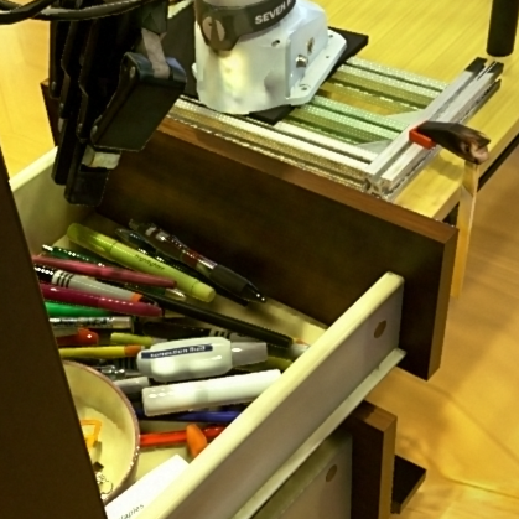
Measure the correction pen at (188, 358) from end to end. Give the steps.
True size ≈ 6.3 cm
Endpoints: (137, 365), (231, 353)
Apparent size = √((231 − 137)² + (365 − 353)²) = 95 px
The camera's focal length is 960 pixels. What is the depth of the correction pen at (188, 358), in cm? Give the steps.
Depth = focal length × true size ÷ apparent size = 960 × 6.3 ÷ 95 = 63.7 cm
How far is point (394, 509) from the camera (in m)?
1.601
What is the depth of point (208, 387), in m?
0.610
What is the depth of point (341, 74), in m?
1.303
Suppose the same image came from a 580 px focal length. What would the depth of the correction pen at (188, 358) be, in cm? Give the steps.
Depth = focal length × true size ÷ apparent size = 580 × 6.3 ÷ 95 = 38.5 cm
